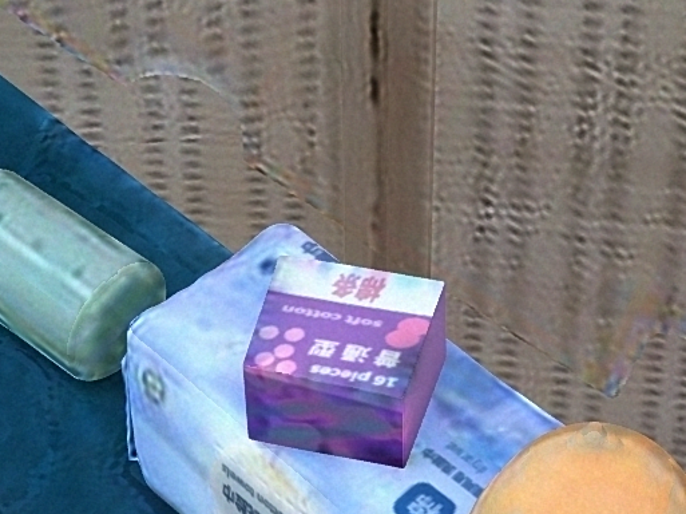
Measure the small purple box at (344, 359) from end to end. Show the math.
Real size ≈ 7.7 cm
Endpoints: (327, 453), (361, 267)
Size in the image = √((361 - 327)² + (453 - 267)²) = 189 px
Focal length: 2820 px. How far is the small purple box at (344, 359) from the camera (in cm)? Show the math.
Distance from the camera = focal length × real size / size in the image = 2820 × 7.7 / 189 = 114.9 cm
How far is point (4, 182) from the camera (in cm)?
133.7
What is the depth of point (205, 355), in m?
1.190
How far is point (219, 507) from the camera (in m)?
1.223
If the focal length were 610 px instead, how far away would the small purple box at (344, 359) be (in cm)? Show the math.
Distance from the camera = focal length × real size / size in the image = 610 × 7.7 / 189 = 24.9 cm
